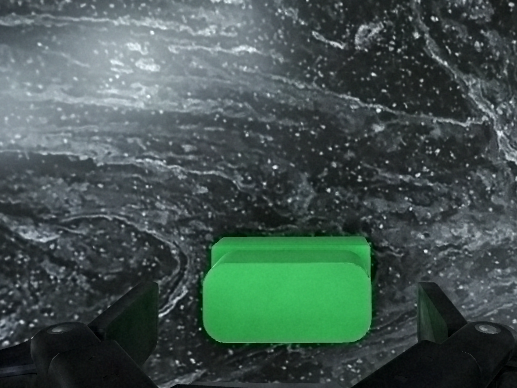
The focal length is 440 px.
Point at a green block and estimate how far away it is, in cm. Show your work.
Location: (267, 288)
Opposite edges: (202, 289), (371, 289)
Size in pixels = 371 - 202 = 169 px
Actual size ≈ 6.0 cm
Distance = focal length × actual size / size in pixels = 440 × 6.0 / 169 = 15.6 cm
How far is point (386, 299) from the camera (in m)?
0.19
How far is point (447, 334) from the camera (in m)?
0.11
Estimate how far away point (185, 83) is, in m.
0.20
